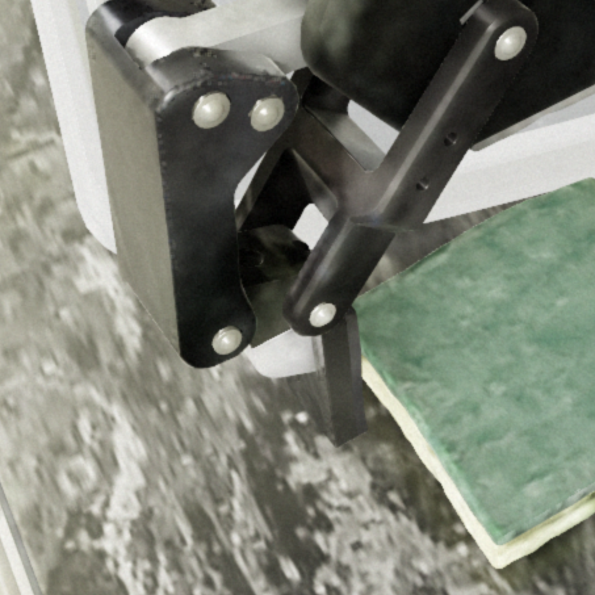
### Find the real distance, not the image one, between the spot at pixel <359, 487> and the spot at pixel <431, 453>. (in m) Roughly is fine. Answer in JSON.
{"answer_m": 0.02}

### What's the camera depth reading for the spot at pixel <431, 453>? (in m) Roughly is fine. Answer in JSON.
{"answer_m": 0.32}

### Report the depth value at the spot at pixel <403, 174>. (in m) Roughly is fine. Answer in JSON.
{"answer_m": 0.23}

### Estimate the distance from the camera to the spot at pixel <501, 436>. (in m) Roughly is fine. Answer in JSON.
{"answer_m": 0.31}

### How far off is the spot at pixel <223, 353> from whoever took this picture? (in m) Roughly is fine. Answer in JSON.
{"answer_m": 0.24}

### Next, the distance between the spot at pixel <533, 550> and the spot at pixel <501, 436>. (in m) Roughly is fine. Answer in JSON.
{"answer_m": 0.03}

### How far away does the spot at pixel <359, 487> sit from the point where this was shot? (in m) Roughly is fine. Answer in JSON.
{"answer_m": 0.33}

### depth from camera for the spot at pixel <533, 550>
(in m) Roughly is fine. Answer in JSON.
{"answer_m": 0.31}

